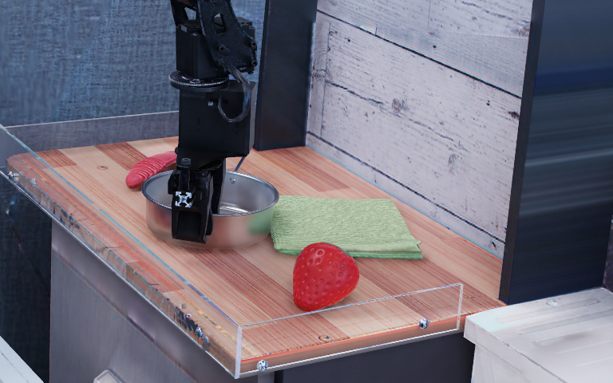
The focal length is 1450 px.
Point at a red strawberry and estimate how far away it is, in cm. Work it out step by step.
Location: (327, 286)
Endpoints: (293, 276), (358, 276)
Span in pixels = 358 - 293 = 65 px
Physical span ~ 4.2 cm
Depth = focal length * physical span / span in pixels = 1450 * 4.2 / 65 = 93.7 cm
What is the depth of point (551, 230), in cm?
94.5
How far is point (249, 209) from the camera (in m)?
1.069
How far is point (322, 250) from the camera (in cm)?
91.3
